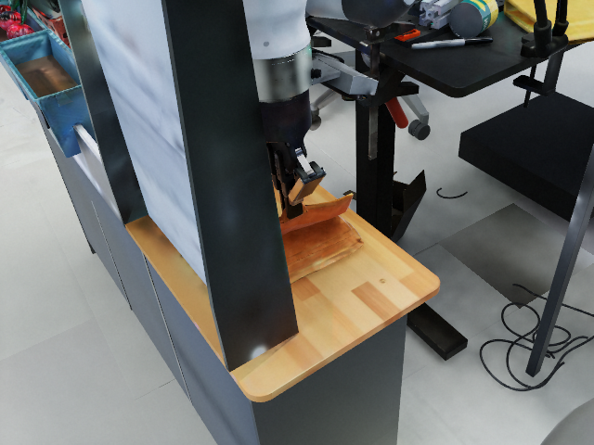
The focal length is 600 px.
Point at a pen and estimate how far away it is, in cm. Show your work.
Pixel: (475, 42)
Edge pixels: (411, 46), (492, 39)
Apparent size = √((492 − 411)² + (46 − 39)²) = 81 px
True size ≈ 13.3 cm
Distance from the camera = focal length × true size ÷ apparent size = 600 × 13.3 ÷ 81 = 98.5 cm
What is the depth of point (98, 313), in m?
1.56
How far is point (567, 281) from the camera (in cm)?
114.9
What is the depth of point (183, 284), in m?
0.82
